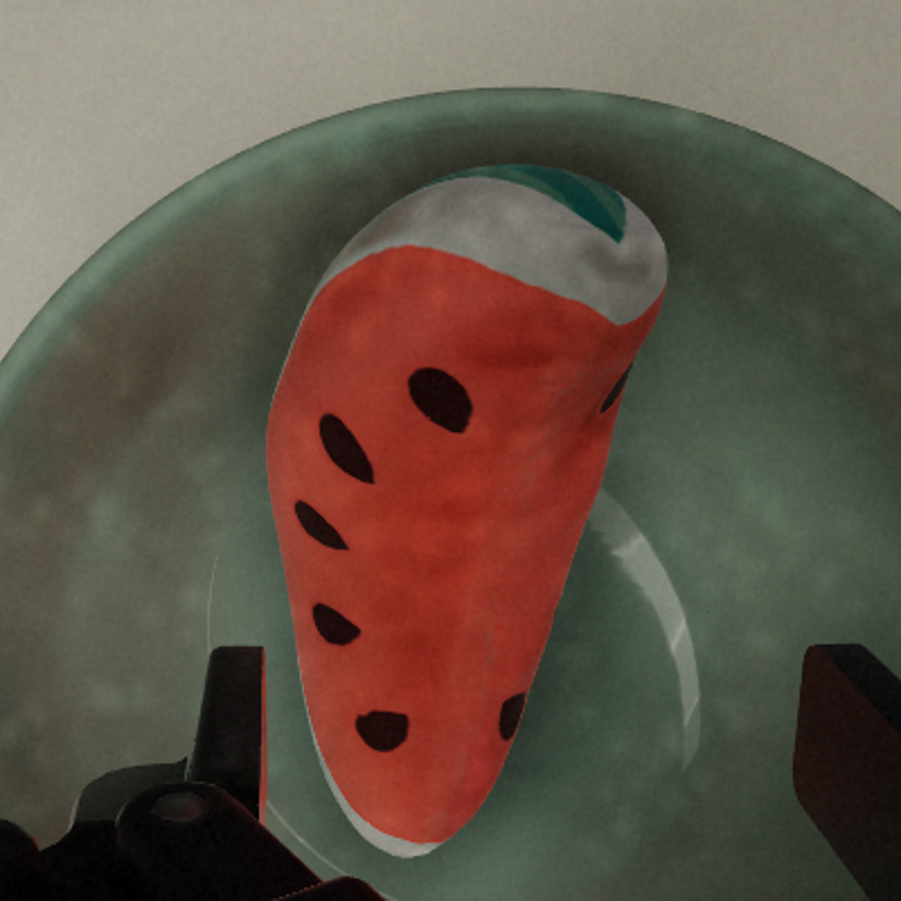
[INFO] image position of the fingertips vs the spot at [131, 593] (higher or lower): Lower
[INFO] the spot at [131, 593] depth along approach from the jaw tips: 0.053m
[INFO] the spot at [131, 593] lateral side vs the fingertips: Left
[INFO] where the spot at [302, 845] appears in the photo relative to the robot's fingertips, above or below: Below
